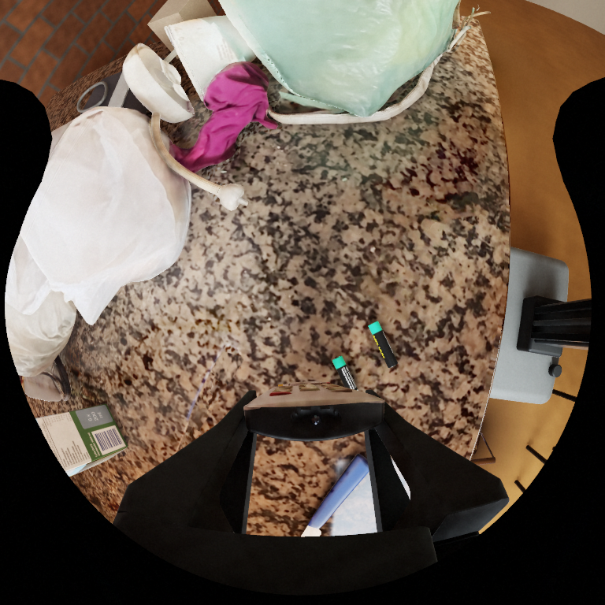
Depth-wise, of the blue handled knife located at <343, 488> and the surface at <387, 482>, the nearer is the surface at <387, 482>.
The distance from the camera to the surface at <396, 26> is 0.167 m.
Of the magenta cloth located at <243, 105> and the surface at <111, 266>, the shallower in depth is the surface at <111, 266>.
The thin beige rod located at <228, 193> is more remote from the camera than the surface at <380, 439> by 0.166 m.
